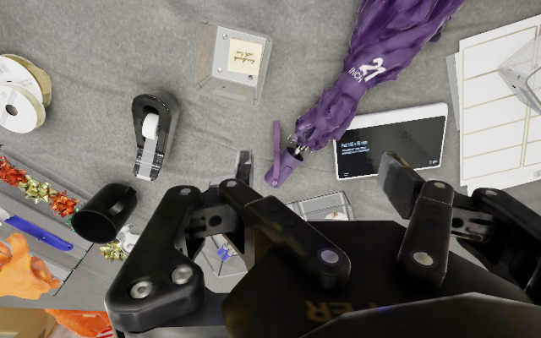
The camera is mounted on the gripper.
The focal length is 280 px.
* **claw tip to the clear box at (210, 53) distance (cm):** 32.9
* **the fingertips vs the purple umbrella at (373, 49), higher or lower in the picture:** lower
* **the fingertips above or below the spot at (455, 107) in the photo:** below
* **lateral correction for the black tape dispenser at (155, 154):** left
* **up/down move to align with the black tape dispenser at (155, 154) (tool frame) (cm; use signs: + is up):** -12.3
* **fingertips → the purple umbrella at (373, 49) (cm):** 27.5
